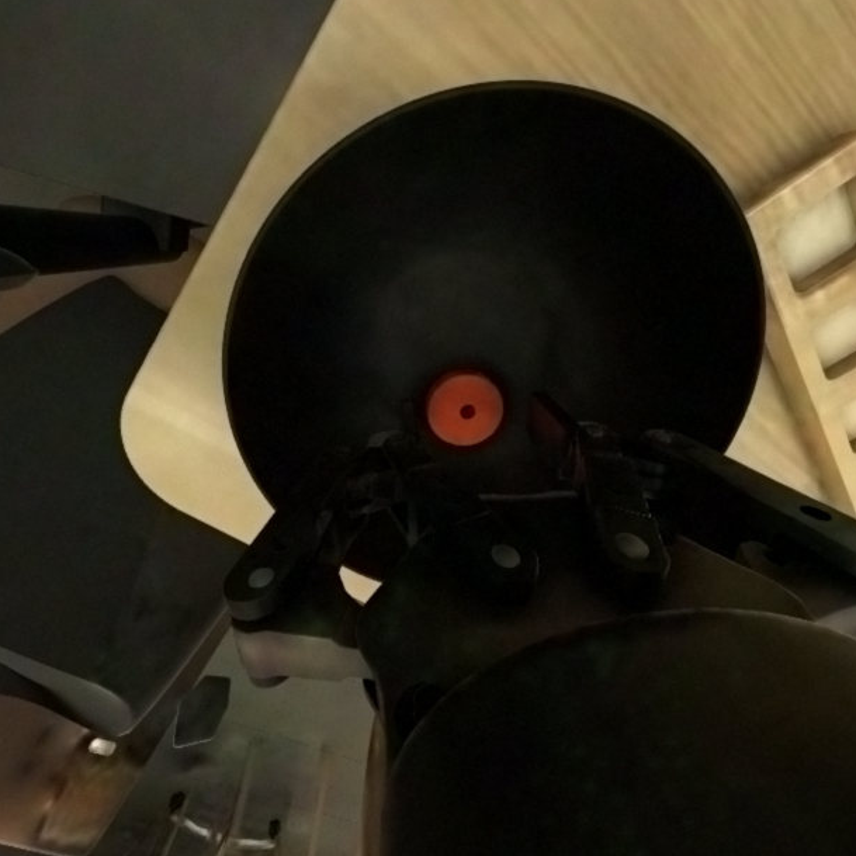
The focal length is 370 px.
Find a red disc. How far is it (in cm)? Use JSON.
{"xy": [461, 429], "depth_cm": 17.9}
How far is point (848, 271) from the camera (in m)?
0.16
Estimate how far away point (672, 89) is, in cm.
14.5
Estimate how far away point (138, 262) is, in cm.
26.4
